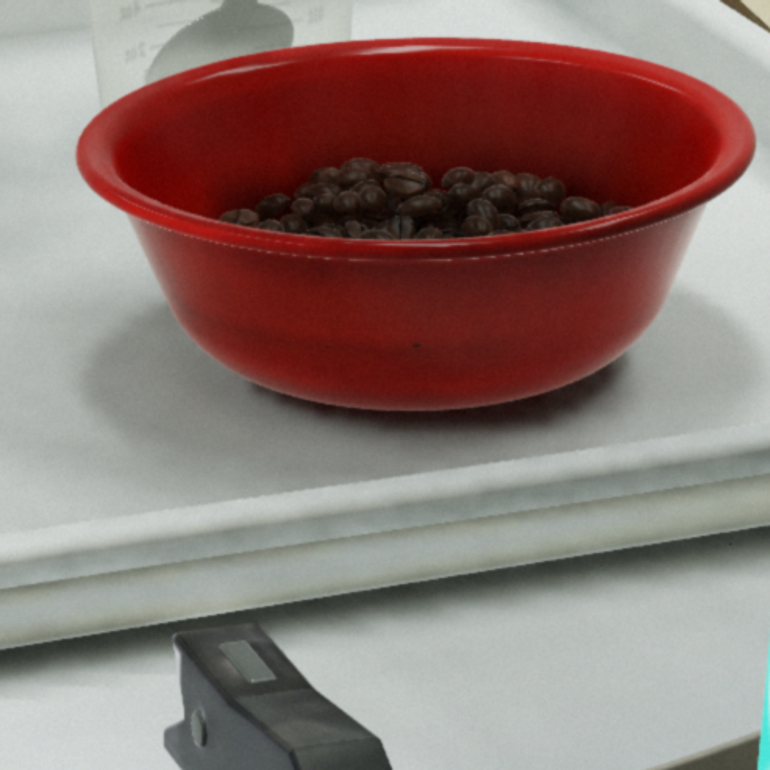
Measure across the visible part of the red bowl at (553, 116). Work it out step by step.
True size ≈ 13.3 cm
Edges: (131, 224), (697, 224)
Apparent size = 697 - 131 = 566 px
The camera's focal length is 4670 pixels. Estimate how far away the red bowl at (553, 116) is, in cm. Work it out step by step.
Distance from the camera = focal length · true size / apparent size = 4670 · 13.3 / 566 = 109.7 cm
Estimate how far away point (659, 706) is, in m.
0.964
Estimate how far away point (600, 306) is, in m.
1.088
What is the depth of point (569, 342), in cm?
109.0
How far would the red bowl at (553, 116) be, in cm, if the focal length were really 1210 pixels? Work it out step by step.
Distance from the camera = focal length · true size / apparent size = 1210 · 13.3 / 566 = 28.4 cm
